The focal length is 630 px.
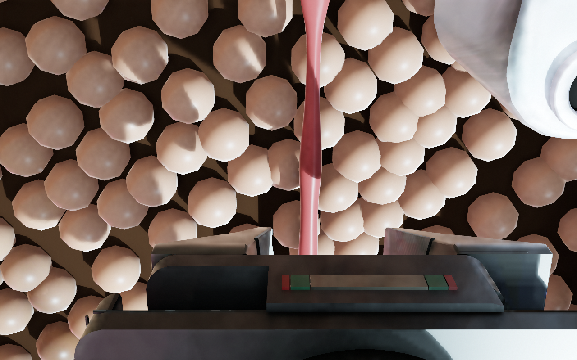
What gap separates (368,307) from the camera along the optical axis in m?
0.113

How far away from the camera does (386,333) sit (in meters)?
0.108

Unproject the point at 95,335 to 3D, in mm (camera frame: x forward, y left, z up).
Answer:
(108, 33, -27)

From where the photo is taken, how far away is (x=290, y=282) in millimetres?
120

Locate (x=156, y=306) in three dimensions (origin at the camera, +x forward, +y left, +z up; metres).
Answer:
(0.130, 0.027, -0.026)

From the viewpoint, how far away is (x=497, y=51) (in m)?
0.156

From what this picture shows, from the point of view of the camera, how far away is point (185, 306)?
0.130 metres

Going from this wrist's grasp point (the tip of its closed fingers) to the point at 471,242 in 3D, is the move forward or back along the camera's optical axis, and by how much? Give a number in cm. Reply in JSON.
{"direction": "back", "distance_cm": 7.2}

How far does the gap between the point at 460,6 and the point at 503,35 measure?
0.036 meters

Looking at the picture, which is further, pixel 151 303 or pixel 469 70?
pixel 469 70

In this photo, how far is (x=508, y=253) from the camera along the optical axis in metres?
0.133

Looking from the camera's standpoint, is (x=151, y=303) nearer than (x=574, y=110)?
Yes

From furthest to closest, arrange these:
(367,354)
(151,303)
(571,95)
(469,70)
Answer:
1. (469,70)
2. (571,95)
3. (151,303)
4. (367,354)

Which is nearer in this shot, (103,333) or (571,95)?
(103,333)

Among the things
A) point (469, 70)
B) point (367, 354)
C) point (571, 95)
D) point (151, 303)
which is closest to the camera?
point (367, 354)

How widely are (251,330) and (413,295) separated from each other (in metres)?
0.031

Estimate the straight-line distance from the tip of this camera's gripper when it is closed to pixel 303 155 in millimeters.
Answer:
34

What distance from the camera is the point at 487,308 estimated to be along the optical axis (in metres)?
0.113

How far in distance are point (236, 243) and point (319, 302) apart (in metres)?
0.030

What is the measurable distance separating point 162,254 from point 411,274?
0.169ft

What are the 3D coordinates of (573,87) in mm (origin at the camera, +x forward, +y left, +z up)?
(154, -70, 23)

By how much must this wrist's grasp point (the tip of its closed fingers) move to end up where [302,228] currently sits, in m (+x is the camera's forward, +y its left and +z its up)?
(0.024, 0.008, 0.004)

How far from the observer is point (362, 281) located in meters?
0.119

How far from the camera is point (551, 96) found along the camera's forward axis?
15.4 centimetres

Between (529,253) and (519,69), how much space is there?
47 mm

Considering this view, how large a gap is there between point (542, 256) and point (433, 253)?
0.086 feet

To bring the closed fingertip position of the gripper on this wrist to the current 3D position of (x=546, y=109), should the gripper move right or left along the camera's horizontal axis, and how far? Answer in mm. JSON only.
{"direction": "right", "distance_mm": 51}
